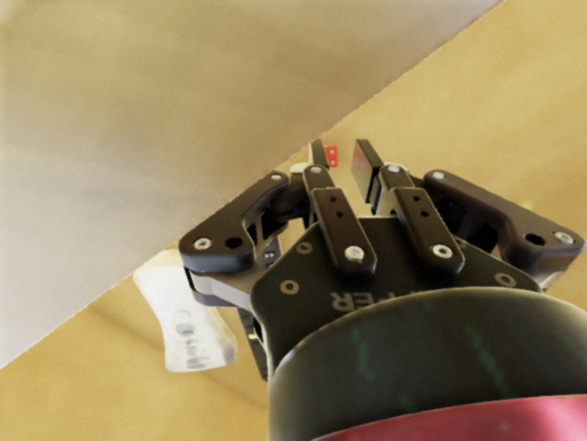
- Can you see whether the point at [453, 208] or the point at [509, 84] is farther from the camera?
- It's the point at [509, 84].
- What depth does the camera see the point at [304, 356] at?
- Around 5.0cm.
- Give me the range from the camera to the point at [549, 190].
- About 23.5cm from the camera.
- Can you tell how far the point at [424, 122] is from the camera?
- About 19.6cm.
